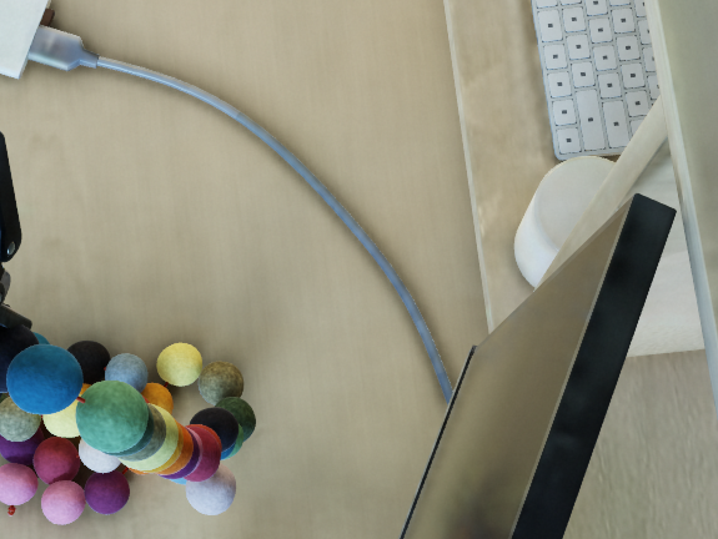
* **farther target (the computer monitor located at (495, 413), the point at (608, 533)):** the point at (608, 533)
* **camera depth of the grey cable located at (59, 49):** 46 inches
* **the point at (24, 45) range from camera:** 46 inches
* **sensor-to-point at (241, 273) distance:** 45 inches
